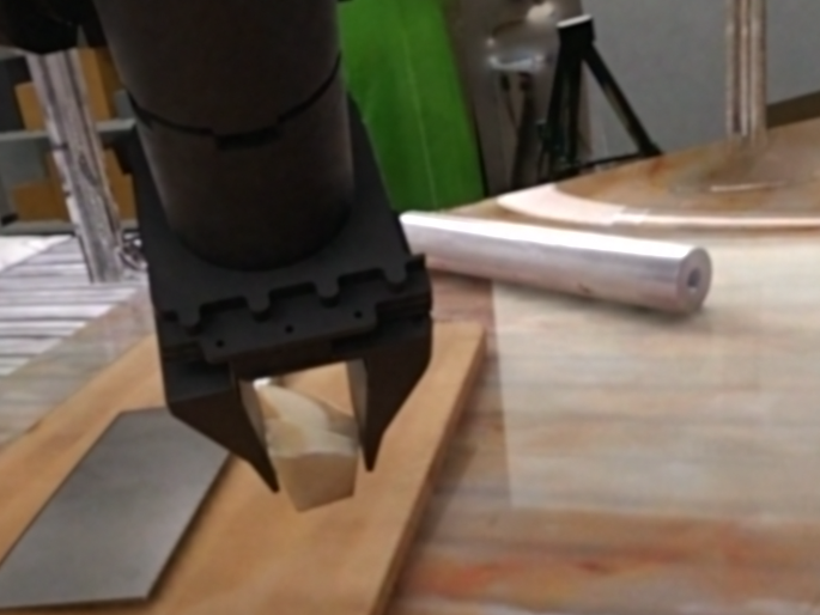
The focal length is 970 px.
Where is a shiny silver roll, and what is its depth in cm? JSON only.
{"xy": [654, 276], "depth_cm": 59.9}
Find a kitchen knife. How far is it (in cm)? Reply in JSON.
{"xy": [89, 536], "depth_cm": 41.7}
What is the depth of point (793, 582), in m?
0.356
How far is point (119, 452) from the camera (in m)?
0.492
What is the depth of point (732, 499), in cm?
41.1
